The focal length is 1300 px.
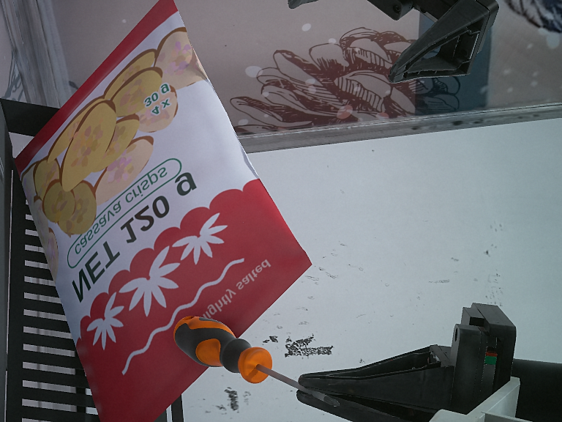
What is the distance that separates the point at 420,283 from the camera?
132.9 centimetres

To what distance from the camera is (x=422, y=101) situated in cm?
155.1

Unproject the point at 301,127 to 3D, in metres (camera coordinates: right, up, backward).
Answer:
(0.024, 0.099, -1.557)

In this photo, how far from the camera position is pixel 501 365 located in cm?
64.0

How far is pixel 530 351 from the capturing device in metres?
1.265

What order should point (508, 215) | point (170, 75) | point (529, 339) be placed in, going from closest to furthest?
point (170, 75) → point (529, 339) → point (508, 215)

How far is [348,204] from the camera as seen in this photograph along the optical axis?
141.0 cm

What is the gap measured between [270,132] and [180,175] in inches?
28.77

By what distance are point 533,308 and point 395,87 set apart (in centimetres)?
35.2

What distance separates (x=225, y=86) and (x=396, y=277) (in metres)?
0.321

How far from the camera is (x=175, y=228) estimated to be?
0.806m

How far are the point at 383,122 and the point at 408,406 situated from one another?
36.96 inches

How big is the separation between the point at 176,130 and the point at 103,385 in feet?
0.560

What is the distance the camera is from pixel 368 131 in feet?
5.082

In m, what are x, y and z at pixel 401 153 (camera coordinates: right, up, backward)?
(0.135, 0.064, -1.459)

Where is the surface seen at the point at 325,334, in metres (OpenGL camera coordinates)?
(0.044, -0.122, -1.290)

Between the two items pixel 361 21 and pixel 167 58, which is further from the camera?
pixel 361 21

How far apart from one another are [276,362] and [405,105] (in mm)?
421

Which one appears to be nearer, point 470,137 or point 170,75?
point 170,75

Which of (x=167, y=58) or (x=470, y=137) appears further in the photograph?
(x=470, y=137)

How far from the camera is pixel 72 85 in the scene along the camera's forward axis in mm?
1469

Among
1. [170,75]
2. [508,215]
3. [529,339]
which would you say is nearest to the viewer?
[170,75]

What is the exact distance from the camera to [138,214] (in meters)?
0.826
